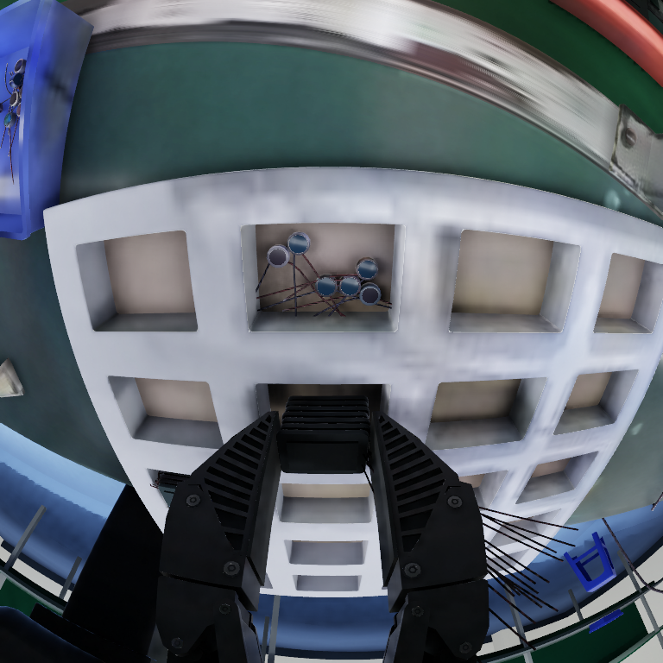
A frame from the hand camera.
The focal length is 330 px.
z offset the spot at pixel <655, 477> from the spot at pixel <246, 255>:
12.2cm.
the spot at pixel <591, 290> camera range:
11.7cm.
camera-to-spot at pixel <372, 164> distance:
12.2cm.
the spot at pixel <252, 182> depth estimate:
10.3cm.
